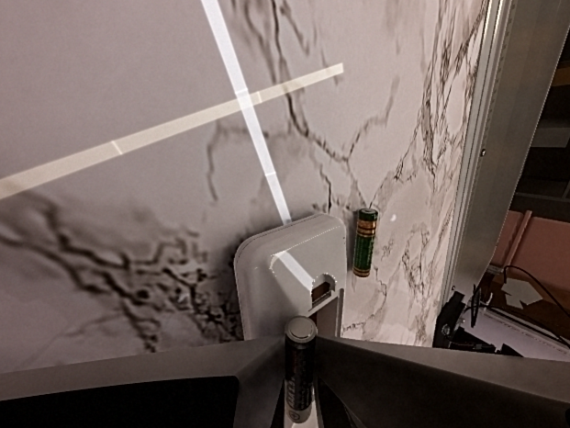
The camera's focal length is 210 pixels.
- Depth of point x=380, y=216 from the viewer?
- Approx. 0.140 m
- closer to camera: point x=427, y=244 or point x=434, y=60?
- Point x=434, y=60
- What's the range from the camera to point x=227, y=166?
- Approx. 0.067 m
- How far into the scene is point x=409, y=187, counting from the camera?
- Approx. 0.157 m
